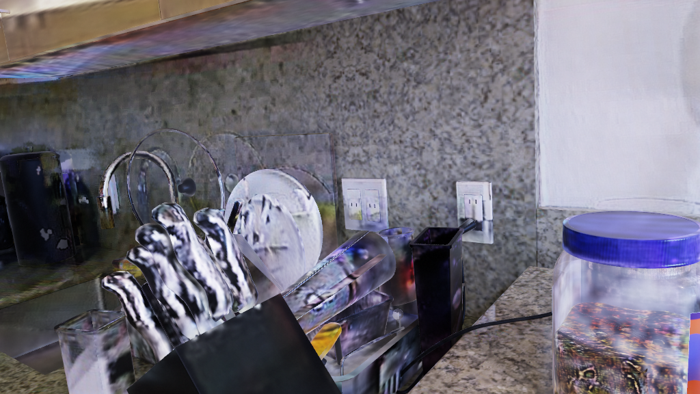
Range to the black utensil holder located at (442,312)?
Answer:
roughly 69.8 cm
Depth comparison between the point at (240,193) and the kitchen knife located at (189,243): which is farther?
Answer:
the point at (240,193)
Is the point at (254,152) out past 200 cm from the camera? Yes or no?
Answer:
no
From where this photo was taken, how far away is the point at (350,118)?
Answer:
roughly 103.7 cm
